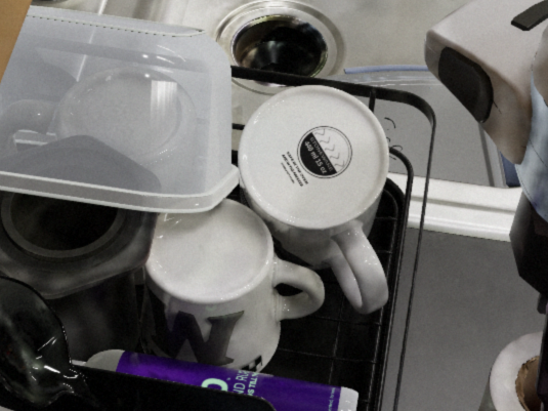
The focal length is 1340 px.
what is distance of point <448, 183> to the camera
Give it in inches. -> 37.2 inches
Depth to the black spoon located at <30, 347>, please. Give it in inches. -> 26.0 inches
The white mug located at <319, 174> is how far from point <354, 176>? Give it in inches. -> 0.8 inches
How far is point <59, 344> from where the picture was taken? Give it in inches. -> 26.3 inches
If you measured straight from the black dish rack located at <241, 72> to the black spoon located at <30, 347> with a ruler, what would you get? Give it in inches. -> 10.2 inches
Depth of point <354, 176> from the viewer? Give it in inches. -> 29.6 inches
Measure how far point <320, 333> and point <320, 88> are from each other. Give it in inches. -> 6.7 inches
